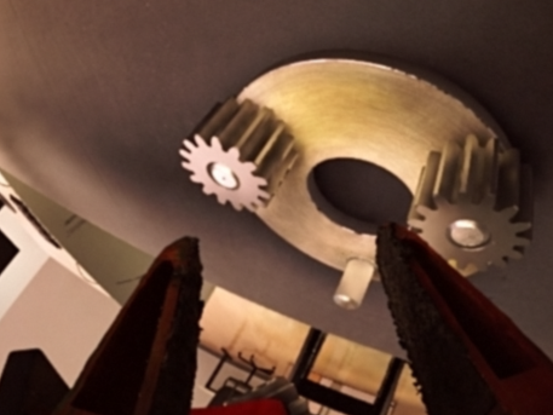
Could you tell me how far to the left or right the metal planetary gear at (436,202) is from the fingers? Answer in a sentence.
Laterally, the metal planetary gear at (436,202) lies away from the gripper tips by 0.045 m to the right.
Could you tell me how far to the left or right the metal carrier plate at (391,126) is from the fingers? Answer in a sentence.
Laterally, the metal carrier plate at (391,126) lies away from the gripper tips by 0.039 m to the right.
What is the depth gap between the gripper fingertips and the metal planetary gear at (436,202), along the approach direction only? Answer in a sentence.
Moving straight along its axis, the tool tip reaches the level of the metal planetary gear at (436,202) after 0.011 m.
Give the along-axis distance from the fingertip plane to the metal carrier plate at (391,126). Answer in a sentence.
The gripper's remaining advance to be level with the metal carrier plate at (391,126) is 0.041 m.
